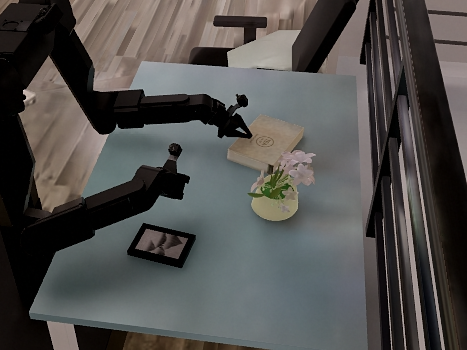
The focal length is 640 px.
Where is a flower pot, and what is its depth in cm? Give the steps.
Position in the image: (267, 204)
Opposite edges: (261, 216), (304, 152)
Apparent span = sqrt((304 - 261)**2 + (216 - 152)**2) = 77 px
Actual span ~ 21.2 cm
Depth = focal length * actual span / apparent span = 640 * 21.2 / 77 = 176.2 cm
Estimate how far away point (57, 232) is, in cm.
148.1
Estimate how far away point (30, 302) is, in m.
2.173
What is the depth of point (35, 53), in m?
1.605
